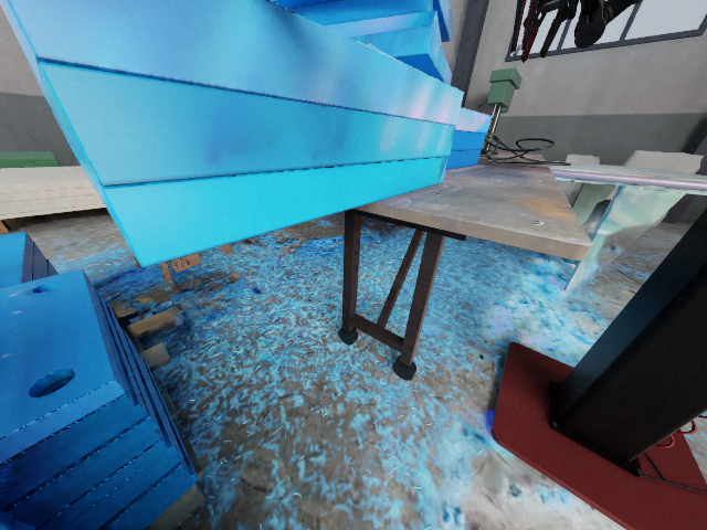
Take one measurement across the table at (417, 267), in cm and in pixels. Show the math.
Real size ≈ 72.1 cm
Opposite edges: (342, 320), (552, 173)
Apparent size = √((552 − 342)² + (320 − 173)²) = 256 px
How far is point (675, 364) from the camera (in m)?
0.478
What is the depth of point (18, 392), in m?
0.274
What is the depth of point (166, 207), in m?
0.088
